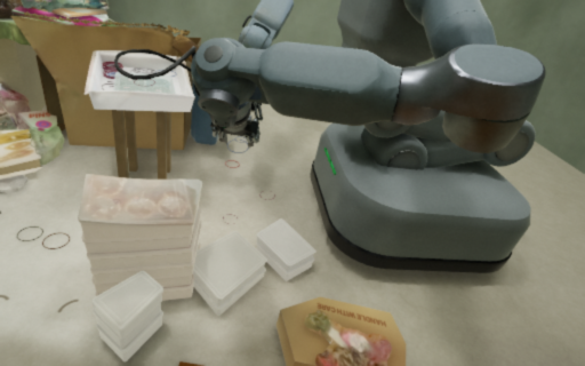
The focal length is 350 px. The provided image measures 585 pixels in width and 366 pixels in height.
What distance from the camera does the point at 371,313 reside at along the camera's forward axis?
0.814m

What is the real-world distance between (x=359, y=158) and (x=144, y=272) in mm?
648

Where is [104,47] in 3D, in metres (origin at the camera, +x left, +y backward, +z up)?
(0.586, -1.089, 0.422)

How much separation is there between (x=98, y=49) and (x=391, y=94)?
3.368ft

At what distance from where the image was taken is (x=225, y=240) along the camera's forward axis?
92.8 centimetres

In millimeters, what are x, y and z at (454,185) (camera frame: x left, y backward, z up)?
(-459, -992, -8)

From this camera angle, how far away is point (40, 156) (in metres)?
1.118

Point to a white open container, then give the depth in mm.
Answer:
(120, 101), 841 mm

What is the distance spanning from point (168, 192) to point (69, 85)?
69.4cm

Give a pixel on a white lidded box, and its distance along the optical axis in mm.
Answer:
[232, 268], 854 mm

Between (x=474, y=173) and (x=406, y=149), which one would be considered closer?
(x=406, y=149)

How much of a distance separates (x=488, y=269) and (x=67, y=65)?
143.2 cm

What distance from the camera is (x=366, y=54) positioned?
0.437 meters

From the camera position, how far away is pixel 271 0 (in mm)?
1125

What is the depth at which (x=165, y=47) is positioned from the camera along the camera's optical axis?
3.734 feet

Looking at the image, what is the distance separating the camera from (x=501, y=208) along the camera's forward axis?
951 millimetres

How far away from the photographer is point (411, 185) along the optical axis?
95.0 cm

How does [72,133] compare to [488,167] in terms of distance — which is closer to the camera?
[488,167]
